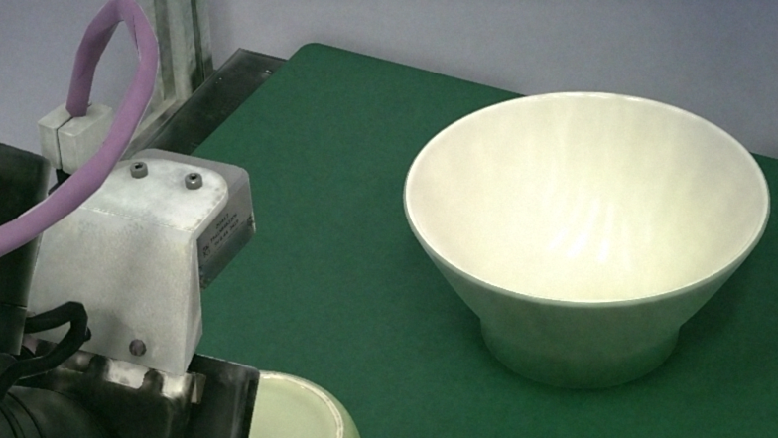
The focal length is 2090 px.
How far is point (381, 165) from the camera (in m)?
1.051
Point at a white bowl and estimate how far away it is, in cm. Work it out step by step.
Position in the image: (577, 196)
Edge pixels: (520, 98), (677, 339)
Span in the image = √((677 − 520)² + (339 − 98)²) = 288 px
True span ≈ 13.3 cm
Distance = focal length × true span / span in the image = 2090 × 13.3 / 288 = 96.5 cm
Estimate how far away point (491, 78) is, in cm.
111.1
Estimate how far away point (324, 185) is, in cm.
104.1
